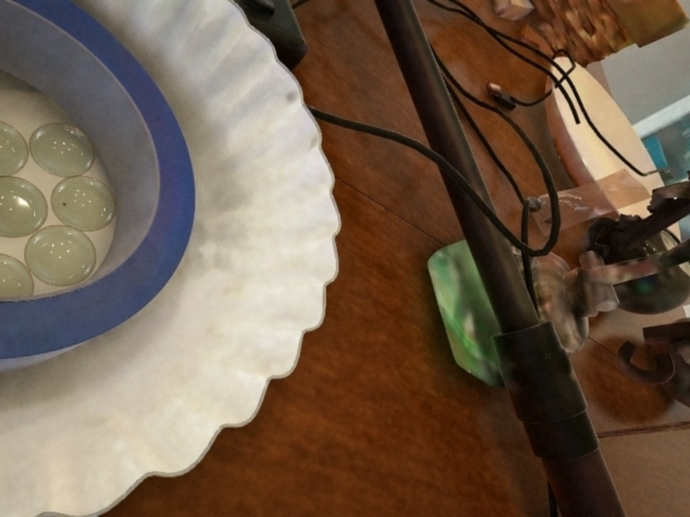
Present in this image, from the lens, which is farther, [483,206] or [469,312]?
[469,312]

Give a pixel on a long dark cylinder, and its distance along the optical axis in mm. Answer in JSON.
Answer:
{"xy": [566, 439], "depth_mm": 209}

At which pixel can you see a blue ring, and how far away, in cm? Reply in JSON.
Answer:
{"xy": [39, 37], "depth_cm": 12.4}

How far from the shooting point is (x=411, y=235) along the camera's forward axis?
25.9 centimetres

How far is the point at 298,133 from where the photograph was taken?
0.520 ft

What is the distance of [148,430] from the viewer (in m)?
0.109

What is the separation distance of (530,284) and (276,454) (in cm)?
14.4

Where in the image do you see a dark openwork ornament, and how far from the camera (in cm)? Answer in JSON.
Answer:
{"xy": [581, 288], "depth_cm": 28.3}

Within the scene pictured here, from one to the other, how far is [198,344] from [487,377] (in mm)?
146

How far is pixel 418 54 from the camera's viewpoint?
9.50 inches

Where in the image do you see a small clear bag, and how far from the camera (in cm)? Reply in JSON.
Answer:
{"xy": [596, 202], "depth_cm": 34.9}

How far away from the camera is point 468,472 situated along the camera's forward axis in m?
0.216

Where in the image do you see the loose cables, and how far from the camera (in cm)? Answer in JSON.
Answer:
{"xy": [519, 195], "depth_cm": 33.5}

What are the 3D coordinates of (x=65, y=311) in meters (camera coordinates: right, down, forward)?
(-0.065, 0.012, 0.101)

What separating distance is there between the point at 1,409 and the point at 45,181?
0.072 m

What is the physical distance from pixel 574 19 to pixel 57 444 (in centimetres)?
65.3

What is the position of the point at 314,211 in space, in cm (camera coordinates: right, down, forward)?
(-1.0, -1.6, 15.2)

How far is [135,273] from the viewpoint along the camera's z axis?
11.7 cm

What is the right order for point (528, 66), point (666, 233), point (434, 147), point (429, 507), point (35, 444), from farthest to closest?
point (528, 66)
point (666, 233)
point (434, 147)
point (429, 507)
point (35, 444)

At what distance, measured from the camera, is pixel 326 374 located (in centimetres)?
18.5

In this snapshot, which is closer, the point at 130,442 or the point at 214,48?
the point at 130,442

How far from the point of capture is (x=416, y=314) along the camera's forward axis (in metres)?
0.235
